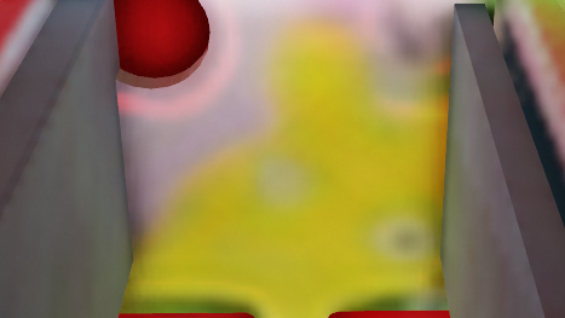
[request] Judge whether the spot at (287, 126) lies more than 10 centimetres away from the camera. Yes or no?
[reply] No.
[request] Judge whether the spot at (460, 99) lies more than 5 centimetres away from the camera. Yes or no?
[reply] Yes.
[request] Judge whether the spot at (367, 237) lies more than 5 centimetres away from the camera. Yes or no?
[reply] Yes.
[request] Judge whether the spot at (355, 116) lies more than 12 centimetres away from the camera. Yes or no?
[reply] No.
